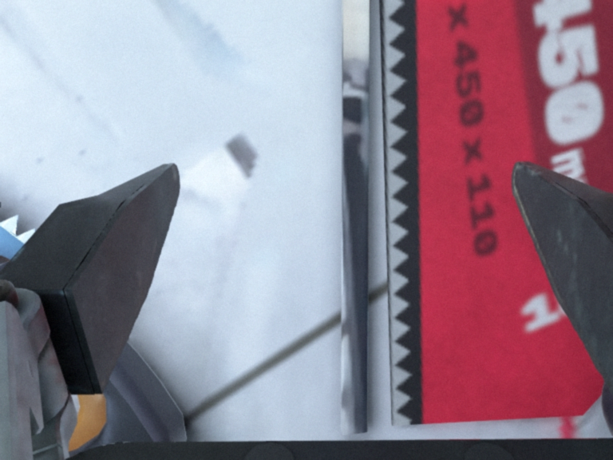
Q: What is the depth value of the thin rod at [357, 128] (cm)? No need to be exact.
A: I'd say 19 cm.
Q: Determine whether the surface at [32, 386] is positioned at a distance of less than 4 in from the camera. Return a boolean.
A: True
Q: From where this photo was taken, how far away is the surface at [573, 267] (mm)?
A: About 100 mm from the camera.
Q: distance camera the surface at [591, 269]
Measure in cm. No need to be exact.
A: 9 cm from the camera.
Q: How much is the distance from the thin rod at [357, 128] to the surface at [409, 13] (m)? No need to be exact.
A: About 0.04 m.
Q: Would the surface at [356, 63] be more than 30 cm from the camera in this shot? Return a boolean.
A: False
